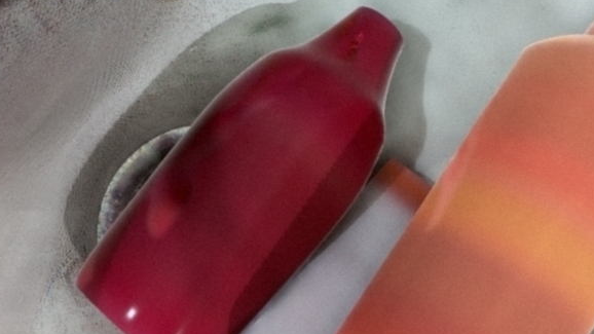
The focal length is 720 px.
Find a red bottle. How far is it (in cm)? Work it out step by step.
Position in the image: (247, 182)
Edges: (192, 123), (327, 236)
Apparent size = √((327 − 192)² + (236 − 123)²) = 176 px
Actual size ≈ 7.7 cm
Distance from the camera = focal length × actual size / apparent size = 720 × 7.7 / 176 = 31.5 cm
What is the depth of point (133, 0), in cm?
31.7
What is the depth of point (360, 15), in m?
0.325
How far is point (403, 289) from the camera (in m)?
0.250
